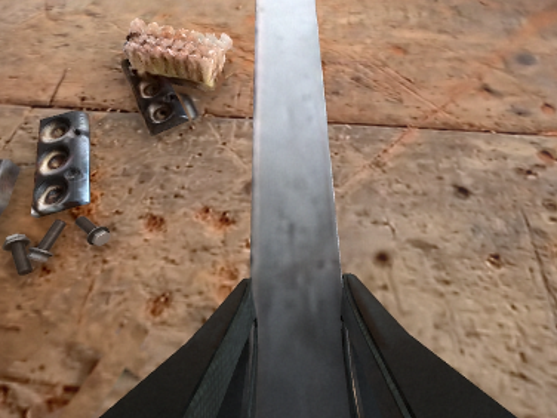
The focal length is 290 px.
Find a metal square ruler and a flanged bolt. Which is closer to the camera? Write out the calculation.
Metal square ruler: at (294, 205), depth ≈ 10.4 cm
Flanged bolt: at (15, 245), depth ≈ 18.4 cm
Compare the depths: 10.4 < 18.4
Closer: metal square ruler
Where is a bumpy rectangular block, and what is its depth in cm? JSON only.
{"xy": [151, 52], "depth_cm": 23.1}
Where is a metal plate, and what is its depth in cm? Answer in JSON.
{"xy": [71, 128], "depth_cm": 22.7}
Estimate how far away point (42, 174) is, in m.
0.209
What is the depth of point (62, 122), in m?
0.234
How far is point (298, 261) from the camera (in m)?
0.096
